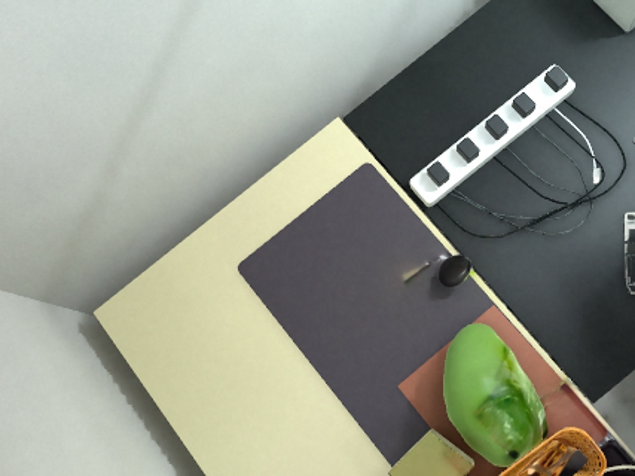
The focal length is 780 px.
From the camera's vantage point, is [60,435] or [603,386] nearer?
[60,435]

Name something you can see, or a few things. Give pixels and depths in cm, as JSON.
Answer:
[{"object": "green bag", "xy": [484, 399], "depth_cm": 112.7}, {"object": "container", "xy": [552, 454], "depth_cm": 115.2}]

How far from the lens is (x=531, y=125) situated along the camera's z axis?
4.422 ft

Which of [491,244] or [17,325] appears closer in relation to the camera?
[17,325]

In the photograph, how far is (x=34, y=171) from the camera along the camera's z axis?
104.0 centimetres

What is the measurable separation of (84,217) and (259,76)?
352 mm

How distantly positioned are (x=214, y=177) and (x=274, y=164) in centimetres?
16.7

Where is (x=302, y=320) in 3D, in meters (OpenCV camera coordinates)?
(-0.025, 0.140, 1.321)

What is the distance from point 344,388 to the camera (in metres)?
1.286

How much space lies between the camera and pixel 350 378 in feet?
4.225

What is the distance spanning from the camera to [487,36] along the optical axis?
4.598 ft

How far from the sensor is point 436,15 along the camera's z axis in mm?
1472

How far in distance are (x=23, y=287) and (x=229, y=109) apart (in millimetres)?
446

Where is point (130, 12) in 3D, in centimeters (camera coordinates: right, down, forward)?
(-21.7, -26.1, 90.8)

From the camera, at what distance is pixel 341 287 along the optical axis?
132.3 cm

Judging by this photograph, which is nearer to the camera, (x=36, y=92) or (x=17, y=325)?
(x=36, y=92)

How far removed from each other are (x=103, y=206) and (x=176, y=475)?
477 millimetres

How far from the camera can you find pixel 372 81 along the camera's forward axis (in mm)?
1525
